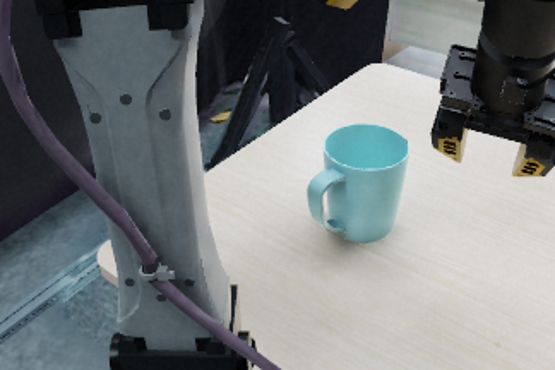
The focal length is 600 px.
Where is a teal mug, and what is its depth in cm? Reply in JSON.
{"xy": [369, 173], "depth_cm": 56.5}
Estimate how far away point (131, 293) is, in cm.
30.8
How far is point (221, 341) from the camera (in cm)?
32.0
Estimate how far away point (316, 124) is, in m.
0.831
